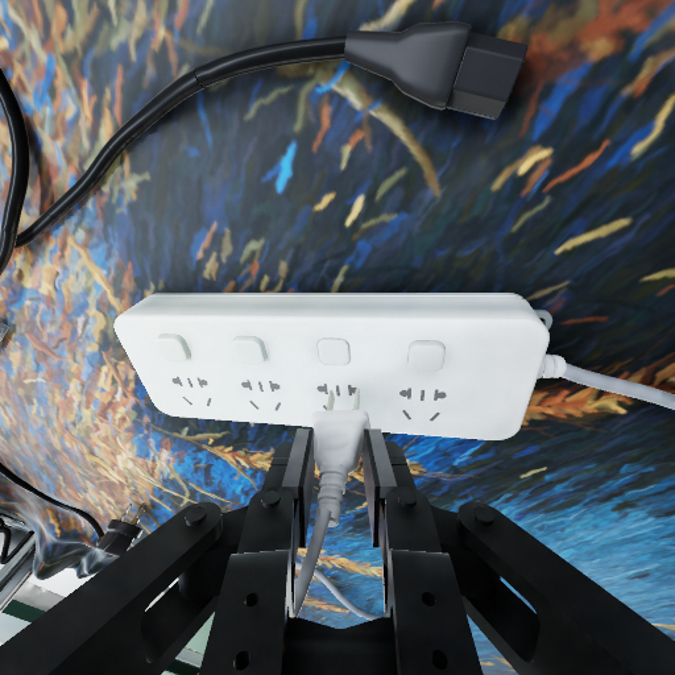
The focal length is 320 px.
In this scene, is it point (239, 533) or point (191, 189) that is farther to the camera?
point (191, 189)

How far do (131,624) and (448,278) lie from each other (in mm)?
153

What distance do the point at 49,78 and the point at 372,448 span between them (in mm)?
199

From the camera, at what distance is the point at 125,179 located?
0.495 ft

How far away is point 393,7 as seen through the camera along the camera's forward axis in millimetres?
105

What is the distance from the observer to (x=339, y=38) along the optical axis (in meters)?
0.106

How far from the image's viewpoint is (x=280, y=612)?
55 millimetres

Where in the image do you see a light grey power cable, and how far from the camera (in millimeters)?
(670, 404), 154 millimeters

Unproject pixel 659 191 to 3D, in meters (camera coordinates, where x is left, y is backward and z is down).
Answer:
(-0.121, -0.120, -0.055)

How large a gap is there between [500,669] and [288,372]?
1.881 feet

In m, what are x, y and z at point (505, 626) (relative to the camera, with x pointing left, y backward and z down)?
(-0.039, -0.075, 0.068)

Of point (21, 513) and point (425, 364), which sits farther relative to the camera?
point (21, 513)

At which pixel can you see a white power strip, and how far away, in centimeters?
(425, 339), 13.9 centimeters

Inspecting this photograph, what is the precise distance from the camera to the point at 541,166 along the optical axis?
12.0cm

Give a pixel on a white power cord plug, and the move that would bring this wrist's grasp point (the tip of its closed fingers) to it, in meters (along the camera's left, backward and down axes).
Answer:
(339, 459), offset (0.000, 0.006, -0.002)

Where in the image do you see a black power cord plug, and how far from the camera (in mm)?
(124, 531), 312 mm

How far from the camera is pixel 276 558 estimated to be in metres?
0.065

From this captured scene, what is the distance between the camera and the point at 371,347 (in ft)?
0.478

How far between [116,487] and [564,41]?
17.62 inches

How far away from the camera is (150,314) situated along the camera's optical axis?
0.158 metres

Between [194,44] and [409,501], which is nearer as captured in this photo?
[409,501]
